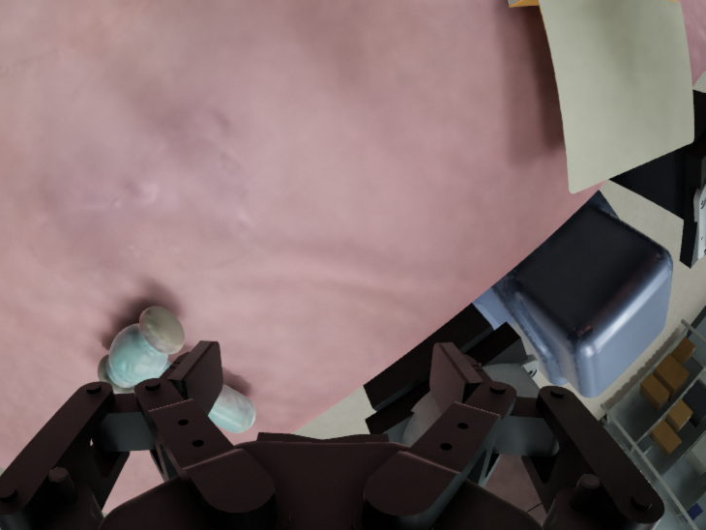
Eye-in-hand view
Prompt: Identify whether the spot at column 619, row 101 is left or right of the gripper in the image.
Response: Right for the spot at column 619, row 101.

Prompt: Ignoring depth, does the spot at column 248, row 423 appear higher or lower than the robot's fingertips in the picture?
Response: In the picture, the spot at column 248, row 423 appears lower than the robot's fingertips.

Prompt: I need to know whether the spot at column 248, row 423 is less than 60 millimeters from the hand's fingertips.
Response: no

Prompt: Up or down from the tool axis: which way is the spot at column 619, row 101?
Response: For pointing at the spot at column 619, row 101, the required vertical shift in the end effector's frame is up.

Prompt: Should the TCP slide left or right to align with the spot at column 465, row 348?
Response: right

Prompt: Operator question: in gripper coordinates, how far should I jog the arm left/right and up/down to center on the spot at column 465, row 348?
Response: To center the spot at column 465, row 348 on the tool axis, the gripper moves 130 millimeters right and 71 millimeters down.

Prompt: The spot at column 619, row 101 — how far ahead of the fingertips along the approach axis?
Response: That'd be 66 millimeters.

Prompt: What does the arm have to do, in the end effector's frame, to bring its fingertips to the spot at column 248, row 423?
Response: Go 62 millimeters left, 100 millimeters down and 96 millimeters forward.

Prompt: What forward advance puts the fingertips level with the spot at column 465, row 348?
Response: I'd say 170 millimeters.

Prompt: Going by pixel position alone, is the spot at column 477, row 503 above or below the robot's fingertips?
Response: The spot at column 477, row 503 appears below the robot's fingertips in the shot.

